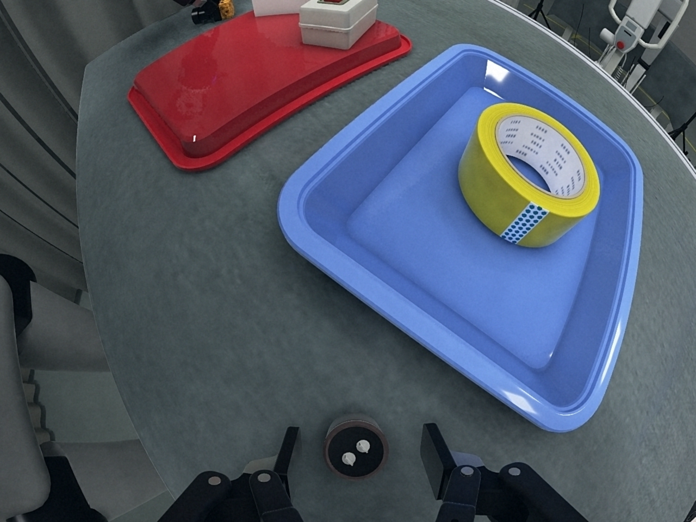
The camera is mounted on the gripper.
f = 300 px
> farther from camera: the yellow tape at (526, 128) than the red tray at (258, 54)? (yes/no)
No.
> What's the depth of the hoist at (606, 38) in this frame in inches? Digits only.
33.3
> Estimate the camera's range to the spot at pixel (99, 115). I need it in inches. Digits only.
11.2
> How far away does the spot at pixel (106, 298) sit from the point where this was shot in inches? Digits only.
7.6
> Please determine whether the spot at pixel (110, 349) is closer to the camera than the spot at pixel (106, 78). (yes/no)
Yes.
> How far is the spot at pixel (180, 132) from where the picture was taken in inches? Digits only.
8.7
